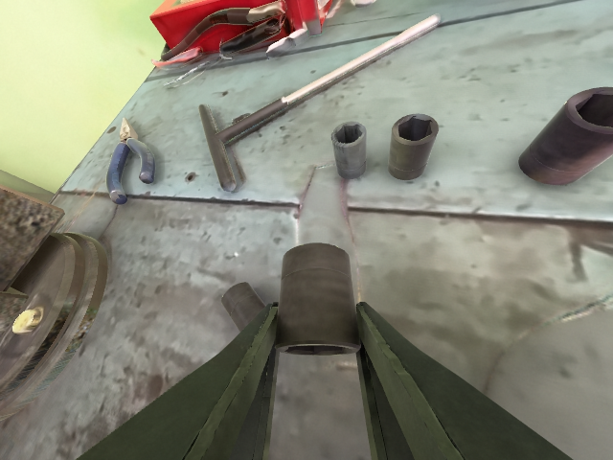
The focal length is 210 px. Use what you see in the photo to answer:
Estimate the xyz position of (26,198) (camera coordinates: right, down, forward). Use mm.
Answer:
(-234, -26, 178)

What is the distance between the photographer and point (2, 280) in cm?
17.3

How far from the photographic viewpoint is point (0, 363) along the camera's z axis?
16.1 centimetres

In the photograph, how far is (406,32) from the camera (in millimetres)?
234

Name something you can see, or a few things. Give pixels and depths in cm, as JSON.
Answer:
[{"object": "dark socket", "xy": [313, 295], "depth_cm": 7.6}, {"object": "dark cable", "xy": [215, 19], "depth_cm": 30.3}, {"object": "blue handled pliers", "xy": [128, 140], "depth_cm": 28.1}]

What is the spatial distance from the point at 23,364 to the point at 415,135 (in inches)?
13.29

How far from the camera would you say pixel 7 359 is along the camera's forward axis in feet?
0.53

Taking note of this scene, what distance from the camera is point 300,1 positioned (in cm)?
27.3

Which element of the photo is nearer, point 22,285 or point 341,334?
point 341,334

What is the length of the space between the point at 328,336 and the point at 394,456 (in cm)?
3.6

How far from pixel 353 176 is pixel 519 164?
114mm

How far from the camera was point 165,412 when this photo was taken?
3.9 centimetres

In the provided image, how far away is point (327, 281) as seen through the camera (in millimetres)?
79

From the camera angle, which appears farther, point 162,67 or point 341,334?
point 162,67

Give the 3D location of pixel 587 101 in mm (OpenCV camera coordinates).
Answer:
(158, -72, 120)

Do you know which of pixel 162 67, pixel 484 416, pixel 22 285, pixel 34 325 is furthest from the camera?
pixel 162 67

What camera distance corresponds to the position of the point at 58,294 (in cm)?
17.7

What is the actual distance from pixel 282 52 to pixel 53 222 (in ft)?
1.09
